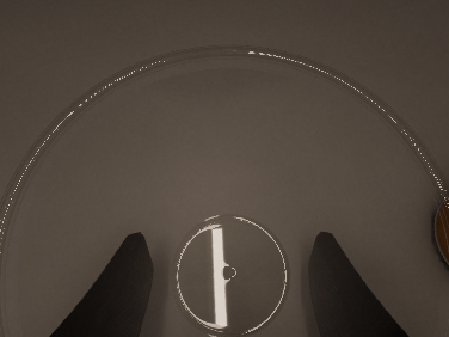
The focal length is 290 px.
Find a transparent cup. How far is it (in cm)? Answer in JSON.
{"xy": [154, 300], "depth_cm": 10.0}
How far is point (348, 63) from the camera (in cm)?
17.3
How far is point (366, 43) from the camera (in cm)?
17.8
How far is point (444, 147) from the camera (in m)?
0.155
